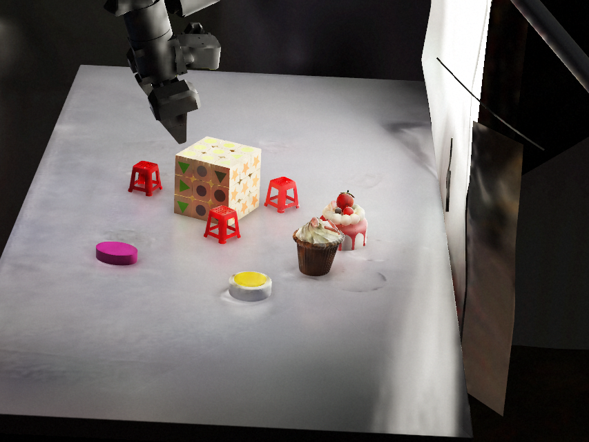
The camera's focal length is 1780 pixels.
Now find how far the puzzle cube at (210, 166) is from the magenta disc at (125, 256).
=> Roughly 0.20 m.
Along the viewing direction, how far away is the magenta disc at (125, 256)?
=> Roughly 2.32 m.
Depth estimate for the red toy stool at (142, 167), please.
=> Roughly 2.54 m.
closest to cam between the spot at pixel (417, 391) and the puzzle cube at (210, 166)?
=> The spot at pixel (417, 391).
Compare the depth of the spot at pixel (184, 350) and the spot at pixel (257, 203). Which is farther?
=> The spot at pixel (257, 203).
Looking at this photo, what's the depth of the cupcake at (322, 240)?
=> Roughly 2.29 m.
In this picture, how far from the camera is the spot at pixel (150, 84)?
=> Roughly 2.42 m.
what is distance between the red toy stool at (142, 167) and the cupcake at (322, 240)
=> Roughly 0.37 m.
